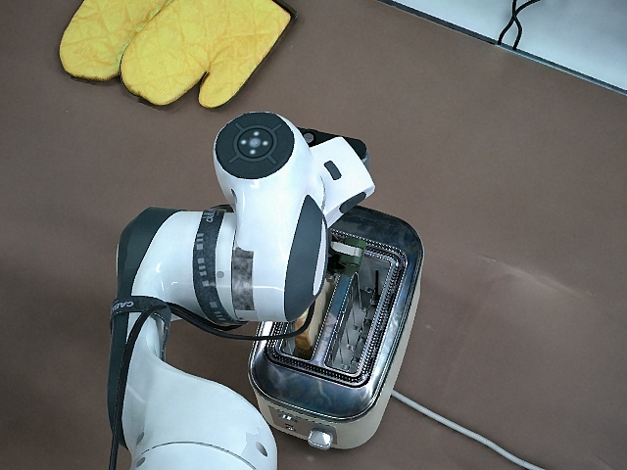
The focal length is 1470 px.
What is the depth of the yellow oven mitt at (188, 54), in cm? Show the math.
Actual size ≈ 18.9 cm
Endpoints: (122, 54), (266, 54)
Size in the image = 266 - 122 = 144 px
Depth = focal length × actual size / size in the image = 1470 × 18.9 / 144 = 192.9 cm
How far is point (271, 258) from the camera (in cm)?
125.5
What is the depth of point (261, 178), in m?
1.246
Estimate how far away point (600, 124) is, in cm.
191.7
